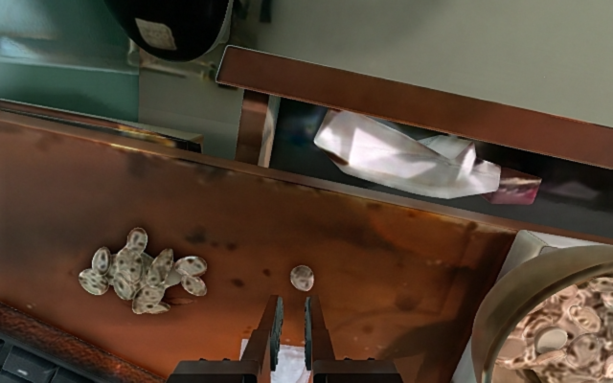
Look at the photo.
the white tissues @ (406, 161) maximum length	159 millimetres
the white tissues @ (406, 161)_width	42 millimetres
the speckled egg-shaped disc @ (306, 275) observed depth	181 millimetres
